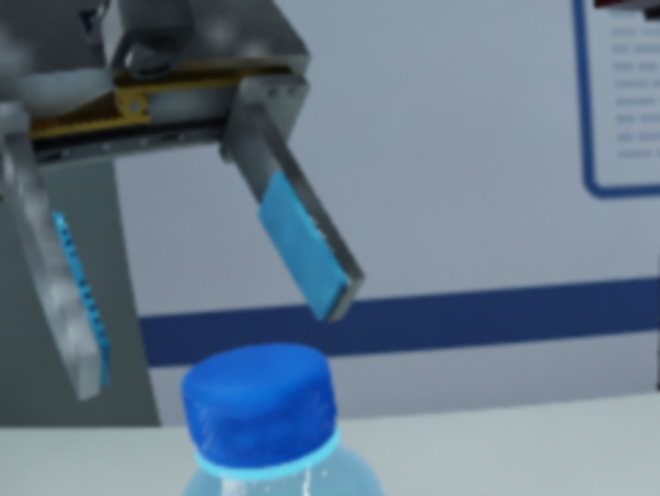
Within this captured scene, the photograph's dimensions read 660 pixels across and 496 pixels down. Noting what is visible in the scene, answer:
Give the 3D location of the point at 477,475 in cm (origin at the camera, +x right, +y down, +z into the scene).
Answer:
(11.2, 17.7, 48.8)

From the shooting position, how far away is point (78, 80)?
20.6 cm

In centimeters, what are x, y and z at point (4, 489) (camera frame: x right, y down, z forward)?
(-31.1, 21.4, 54.8)

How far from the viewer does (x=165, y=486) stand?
1.751ft

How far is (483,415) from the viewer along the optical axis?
0.59 m

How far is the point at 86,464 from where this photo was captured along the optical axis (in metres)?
0.59

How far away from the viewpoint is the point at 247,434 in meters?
0.16

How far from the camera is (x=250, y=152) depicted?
0.24 m

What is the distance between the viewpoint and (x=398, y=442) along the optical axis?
0.56 metres

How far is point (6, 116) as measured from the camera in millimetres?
184

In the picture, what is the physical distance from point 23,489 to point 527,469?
446 mm

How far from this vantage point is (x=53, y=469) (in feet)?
1.91

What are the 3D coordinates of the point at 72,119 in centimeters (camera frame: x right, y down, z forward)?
(-8.7, -4.3, 21.3)
